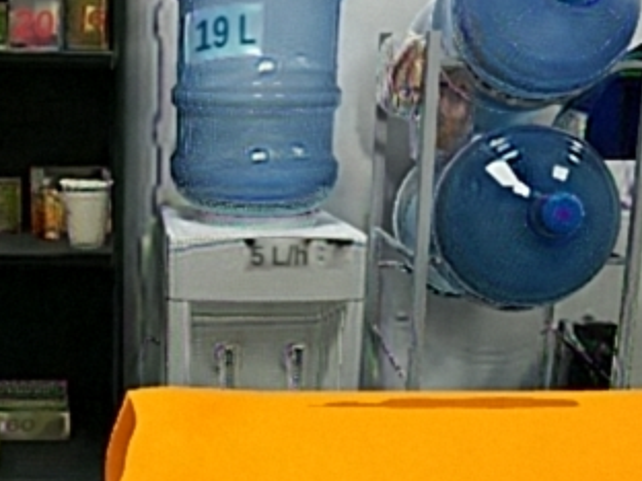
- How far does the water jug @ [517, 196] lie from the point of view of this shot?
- Close to 5.2 ft.
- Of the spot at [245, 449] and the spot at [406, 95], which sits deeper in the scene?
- It would be the spot at [406, 95].
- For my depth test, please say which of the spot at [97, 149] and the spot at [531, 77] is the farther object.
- The spot at [97, 149] is further.
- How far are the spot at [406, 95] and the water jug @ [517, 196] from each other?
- It's about 0.7 ft.
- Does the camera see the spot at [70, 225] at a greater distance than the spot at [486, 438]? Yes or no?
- yes
